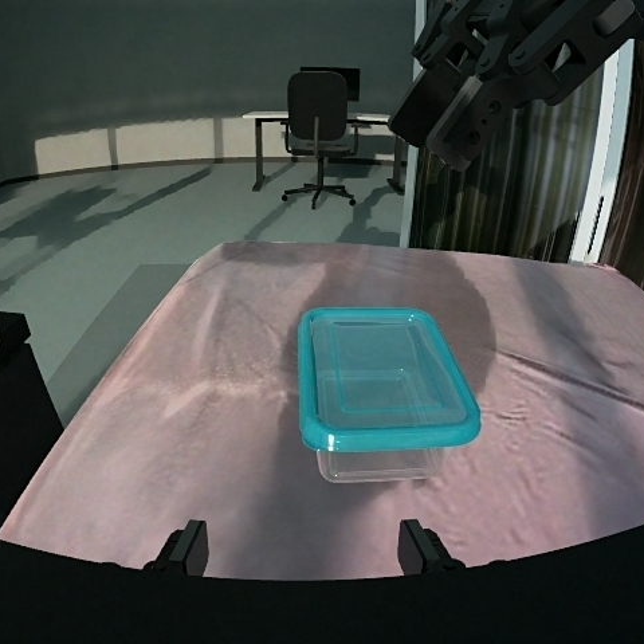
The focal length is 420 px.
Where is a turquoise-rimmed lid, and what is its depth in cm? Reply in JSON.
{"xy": [427, 397], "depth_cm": 24.5}
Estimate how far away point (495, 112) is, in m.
0.145
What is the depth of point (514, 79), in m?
0.128
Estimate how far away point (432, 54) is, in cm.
17.4
